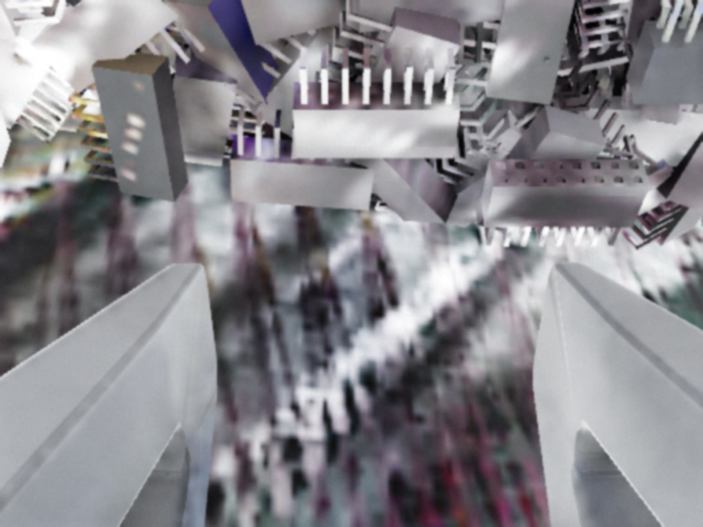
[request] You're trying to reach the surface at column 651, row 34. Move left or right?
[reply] Right.
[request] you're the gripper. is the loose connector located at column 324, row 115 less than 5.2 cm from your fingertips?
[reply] Yep.
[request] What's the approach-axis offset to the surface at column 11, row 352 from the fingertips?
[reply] 2.2 cm.
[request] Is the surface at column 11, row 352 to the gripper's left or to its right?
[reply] Left.
